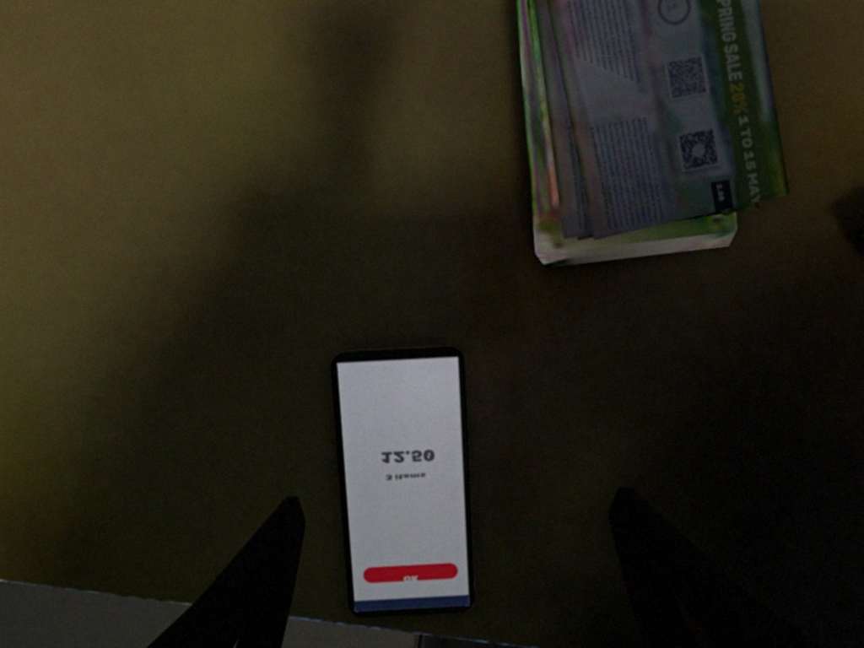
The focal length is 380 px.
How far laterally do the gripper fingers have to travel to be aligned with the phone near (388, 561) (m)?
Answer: left 0.033 m
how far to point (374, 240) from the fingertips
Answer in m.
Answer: 0.149 m
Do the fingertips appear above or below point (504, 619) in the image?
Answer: above
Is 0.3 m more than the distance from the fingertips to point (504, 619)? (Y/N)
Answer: Y
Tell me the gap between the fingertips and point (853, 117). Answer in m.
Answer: 0.299 m
